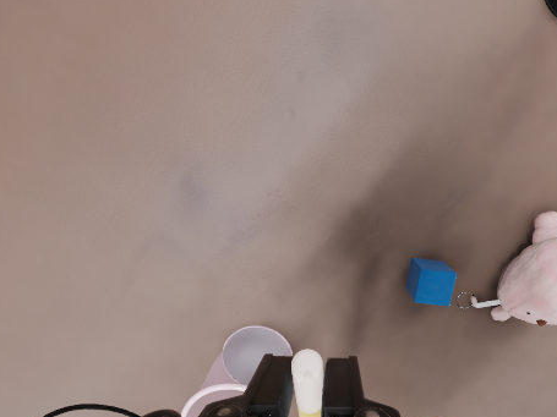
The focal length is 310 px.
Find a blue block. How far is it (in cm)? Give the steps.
Location: (440, 279)
Edges: (407, 279), (454, 285)
Size in the image = √((454 − 407)² + (285 − 279)²) = 47 px
Physical size ≈ 4.4 cm
Depth = focal length × physical size ÷ size in the image = 310 × 4.4 ÷ 47 = 29.0 cm
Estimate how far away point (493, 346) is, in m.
0.348
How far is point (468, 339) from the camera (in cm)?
34.7
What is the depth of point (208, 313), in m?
0.344
